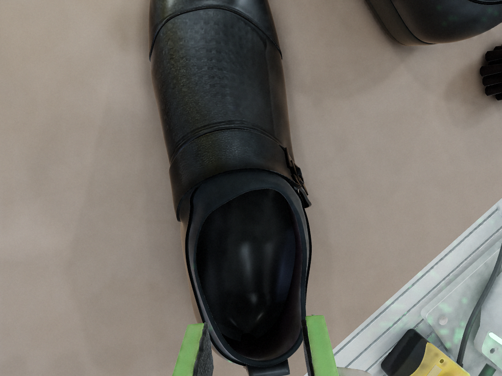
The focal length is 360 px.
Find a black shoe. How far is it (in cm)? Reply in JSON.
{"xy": [245, 189], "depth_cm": 16.3}
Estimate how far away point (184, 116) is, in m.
0.19
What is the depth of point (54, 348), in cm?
25.8
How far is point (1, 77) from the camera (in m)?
0.22
